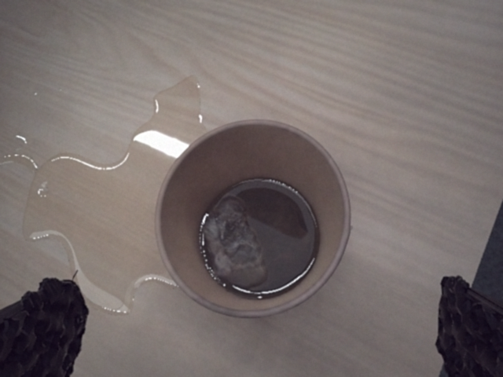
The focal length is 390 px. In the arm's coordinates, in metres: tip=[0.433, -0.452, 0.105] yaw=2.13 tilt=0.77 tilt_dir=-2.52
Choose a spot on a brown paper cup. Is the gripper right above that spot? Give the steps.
Brown paper cup: at (293, 225)
Spot straight below the gripper: (266, 302)
Error right in the picture ≈ 0.013 m
Error up in the picture ≈ 0.037 m
Picture right, in the arm's axes = (cos(yaw), sin(yaw)) = (cos(2.13), sin(2.13)) = (-0.531, 0.848)
Picture up, in the arm's axes = (-sin(yaw), cos(yaw)) = (-0.848, -0.531)
Move = error right × picture right + error up × picture up = 0.013 × (-0.531, 0.848) + 0.037 × (-0.848, -0.531) = (-0.038, -0.009) m
Target = tip + move = (0.433, -0.452) + (-0.038, -0.009) = (0.395, -0.461) m
Length of the move = √((-0.038)² + (-0.009)²) = 0.039 m
Lined up (within 0.02 m)? 0.039 ≥ 0.02, so no
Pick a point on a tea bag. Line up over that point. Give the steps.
Tea bag: at (244, 267)
Spot straight below the gripper: (266, 302)
Error right in the picture ≈ -0.011 m
Error up in the picture ≈ 0.016 m
Picture right, in the arm's axes = (cos(yaw), sin(yaw)) = (cos(2.13), sin(2.13)) = (-0.531, 0.848)
Picture up, in the arm's axes = (-sin(yaw), cos(yaw)) = (-0.848, -0.531)
Move = error right × picture right + error up × picture up = -0.011 × (-0.531, 0.848) + 0.016 × (-0.848, -0.531) = (-0.008, -0.018) m
Target = tip + move = (0.433, -0.452) + (-0.008, -0.018) = (0.425, -0.470) m
Length of the move = √((-0.008)² + (-0.018)²) = 0.01970 m
Lined up already (within 0.02 m)? 0.01970 < 0.02, so yes
